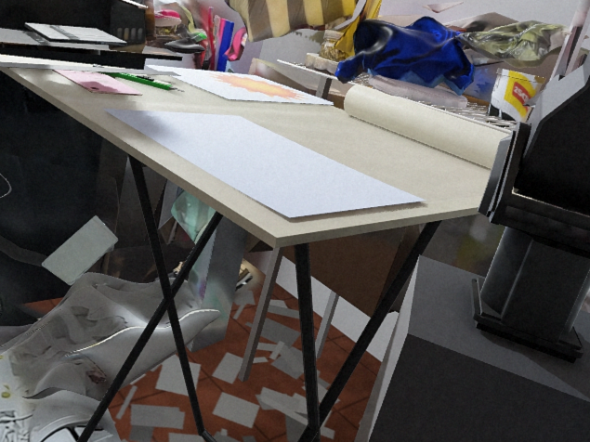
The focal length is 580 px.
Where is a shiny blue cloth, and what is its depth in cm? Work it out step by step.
Location: (409, 45)
Endpoints: (354, 46), (467, 58)
Size in the image = √((467 - 354)² + (58 - 46)²) = 114 px
Physical size ≈ 22.0 cm
Depth = focal length × physical size / size in the image = 580 × 22.0 / 114 = 111.9 cm
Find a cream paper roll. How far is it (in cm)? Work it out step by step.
Location: (413, 124)
Endpoints: (418, 141), (429, 108)
Size in the image = √((429 - 418)² + (141 - 108)²) = 35 px
Physical size ≈ 5.6 cm
Depth = focal length × physical size / size in the image = 580 × 5.6 / 35 = 92.8 cm
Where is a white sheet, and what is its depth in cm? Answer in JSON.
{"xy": [286, 181], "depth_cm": 56.4}
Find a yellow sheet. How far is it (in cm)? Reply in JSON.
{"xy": [373, 4], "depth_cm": 114.3}
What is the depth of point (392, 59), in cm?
110.3
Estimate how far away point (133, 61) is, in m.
1.62
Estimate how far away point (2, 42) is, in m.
1.26
